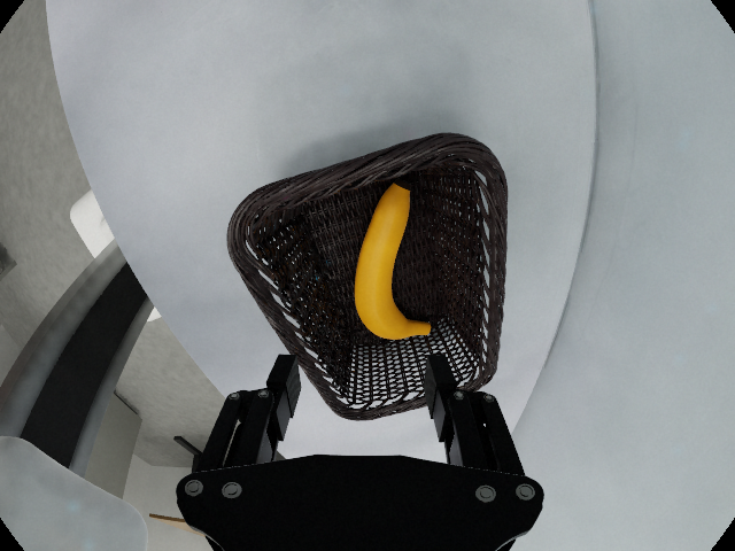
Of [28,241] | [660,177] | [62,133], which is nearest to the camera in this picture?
[660,177]

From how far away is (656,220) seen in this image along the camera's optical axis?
0.225m

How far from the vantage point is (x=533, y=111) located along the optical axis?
0.257 meters

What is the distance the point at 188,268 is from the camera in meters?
0.300

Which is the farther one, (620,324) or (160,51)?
(620,324)

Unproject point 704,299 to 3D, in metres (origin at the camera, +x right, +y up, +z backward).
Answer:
(0.344, -0.024, -0.169)

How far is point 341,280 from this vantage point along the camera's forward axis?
33.9 centimetres

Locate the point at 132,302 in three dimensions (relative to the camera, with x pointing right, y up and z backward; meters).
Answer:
(-0.495, -0.057, -0.505)

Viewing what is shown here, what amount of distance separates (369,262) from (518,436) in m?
0.765

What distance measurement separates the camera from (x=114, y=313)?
0.442m

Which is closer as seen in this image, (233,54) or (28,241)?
(233,54)

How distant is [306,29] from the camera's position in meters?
0.192

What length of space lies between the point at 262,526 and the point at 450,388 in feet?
0.250

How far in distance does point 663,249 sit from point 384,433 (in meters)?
0.580

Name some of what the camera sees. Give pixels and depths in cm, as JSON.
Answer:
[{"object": "dark brown basket", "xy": [338, 210], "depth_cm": 28.9}, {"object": "yellow banana", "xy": [387, 241], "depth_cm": 27.9}]

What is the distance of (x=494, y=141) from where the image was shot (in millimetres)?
273

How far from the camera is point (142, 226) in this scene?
0.262 meters

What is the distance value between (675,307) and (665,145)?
0.176 metres
